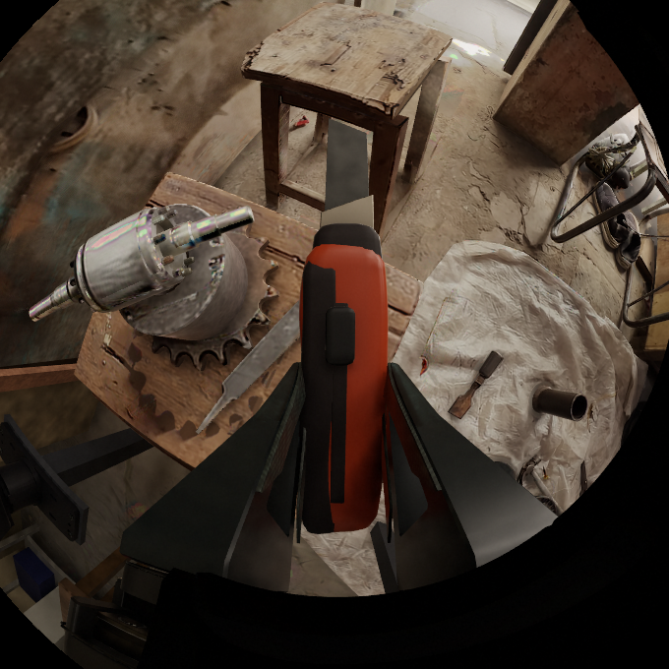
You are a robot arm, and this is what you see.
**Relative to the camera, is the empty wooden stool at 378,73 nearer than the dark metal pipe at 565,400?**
Yep

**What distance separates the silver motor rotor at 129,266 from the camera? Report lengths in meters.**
Approximately 0.132 m

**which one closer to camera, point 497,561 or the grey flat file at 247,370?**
Point 497,561

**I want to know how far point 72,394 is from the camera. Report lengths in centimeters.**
Approximately 54.8 cm

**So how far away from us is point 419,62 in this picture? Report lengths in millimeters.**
Approximately 288 mm

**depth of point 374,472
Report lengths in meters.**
Approximately 0.097 m

